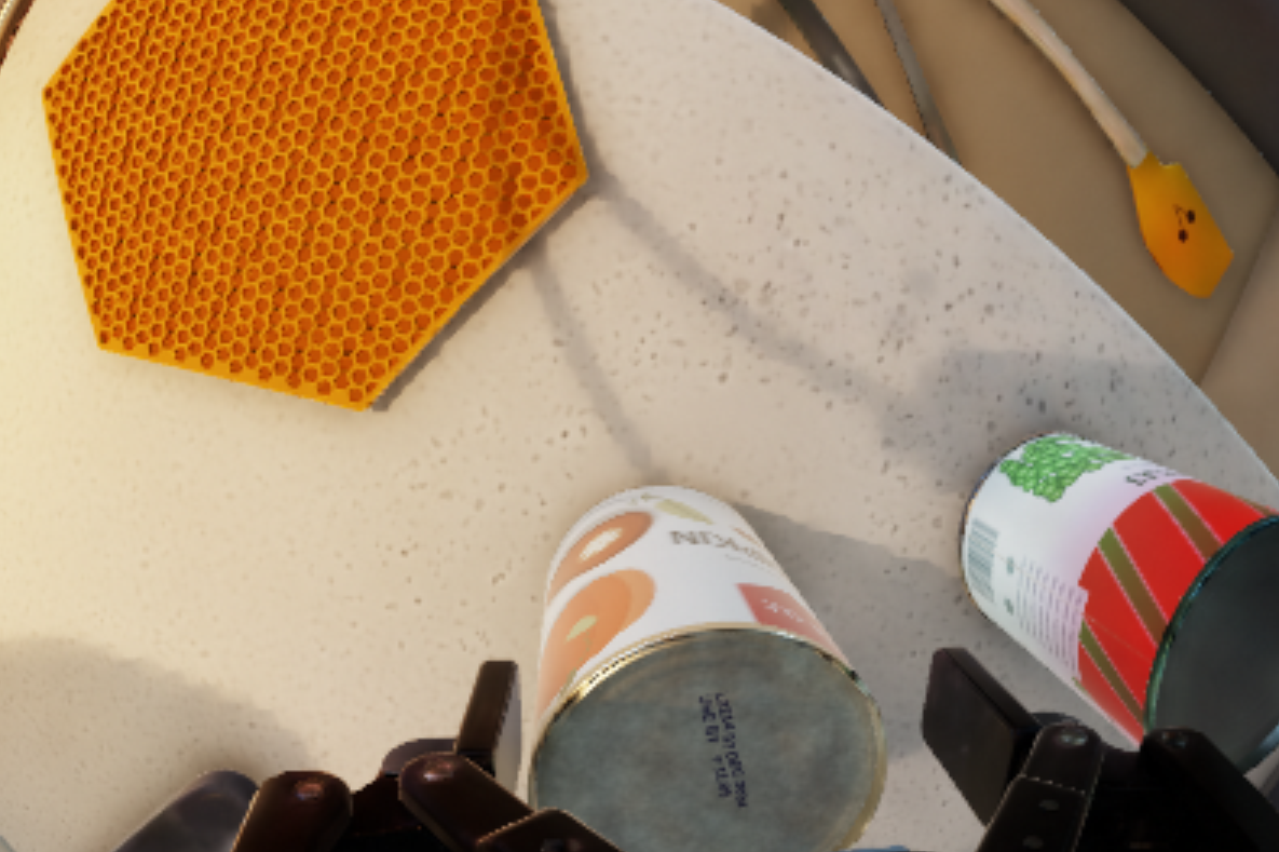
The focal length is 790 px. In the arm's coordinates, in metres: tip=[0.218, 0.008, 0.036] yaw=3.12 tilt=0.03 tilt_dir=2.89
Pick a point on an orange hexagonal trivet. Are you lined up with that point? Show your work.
Orange hexagonal trivet: at (422, 118)
Spot straight below the gripper: (676, 552)
Error right in the image ~ -0.074 m
Error up in the image ~ 0.135 m
Image right, in the arm's axes = (cos(yaw), sin(yaw)) = (cos(3.12), sin(3.12)) = (-1.000, 0.022)
Image up, in the arm's axes = (-sin(yaw), cos(yaw)) = (-0.022, -1.000)
Move = error right * image right + error up * image up = -0.074 * (-1.000, 0.022) + 0.135 * (-0.022, -1.000) = (0.071, -0.137) m
Goal = tip + move = (0.218, 0.008) + (0.071, -0.137) = (0.289, -0.129) m
Distance to move = sqrt(0.071**2 + (-0.137)**2) = 0.154 m
Lined up (within 0.02 m)? 0.154 >= 0.02, so no
